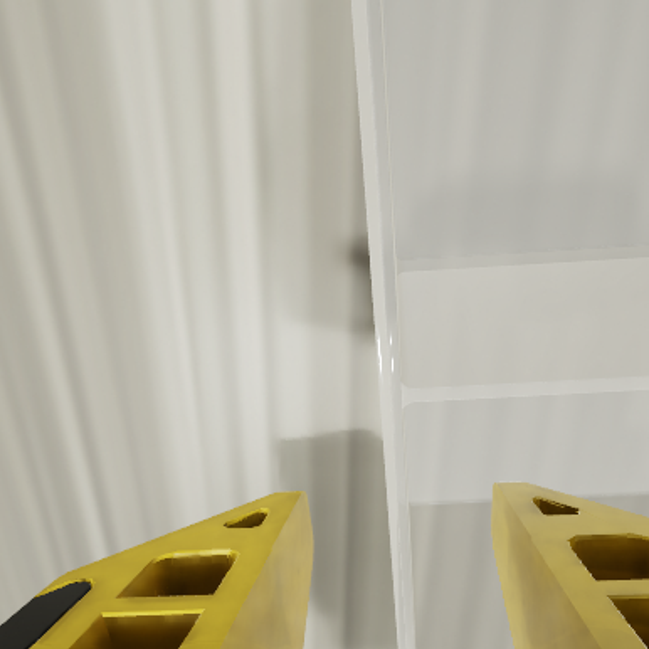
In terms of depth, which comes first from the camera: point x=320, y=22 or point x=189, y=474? Point x=320, y=22.
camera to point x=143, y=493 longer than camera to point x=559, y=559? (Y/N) Y.
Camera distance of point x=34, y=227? 0.119 m.
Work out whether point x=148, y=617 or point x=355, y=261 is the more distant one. Point x=355, y=261.
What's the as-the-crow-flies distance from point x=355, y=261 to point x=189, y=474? 0.074 m.
